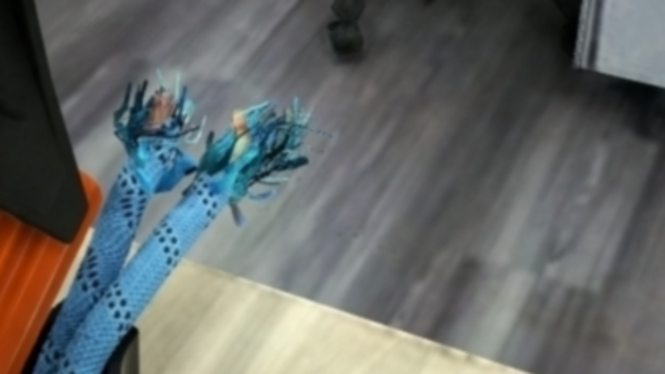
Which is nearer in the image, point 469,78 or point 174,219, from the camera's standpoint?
point 174,219

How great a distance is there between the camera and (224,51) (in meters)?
1.98

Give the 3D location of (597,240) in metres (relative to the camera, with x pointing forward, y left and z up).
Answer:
(1.624, -0.363, -0.073)

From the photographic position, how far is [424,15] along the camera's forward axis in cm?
202.4

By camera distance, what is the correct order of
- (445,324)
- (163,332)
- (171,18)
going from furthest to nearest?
(171,18), (445,324), (163,332)

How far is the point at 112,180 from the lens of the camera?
1.77 metres

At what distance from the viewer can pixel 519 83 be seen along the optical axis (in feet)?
6.16

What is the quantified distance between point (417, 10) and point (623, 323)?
29.13 inches

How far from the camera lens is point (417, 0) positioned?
2056 mm

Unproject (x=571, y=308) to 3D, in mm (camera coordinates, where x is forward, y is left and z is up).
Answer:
(1539, -311, -158)

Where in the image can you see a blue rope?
(125, 297)

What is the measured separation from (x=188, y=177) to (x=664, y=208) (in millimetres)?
686

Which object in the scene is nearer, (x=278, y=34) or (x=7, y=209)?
(x=7, y=209)

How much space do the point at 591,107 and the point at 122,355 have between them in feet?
5.09

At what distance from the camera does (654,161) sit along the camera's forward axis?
173.2 centimetres

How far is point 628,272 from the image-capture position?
157.8cm

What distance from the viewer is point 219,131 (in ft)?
6.01

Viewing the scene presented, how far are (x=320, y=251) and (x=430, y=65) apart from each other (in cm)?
44.1
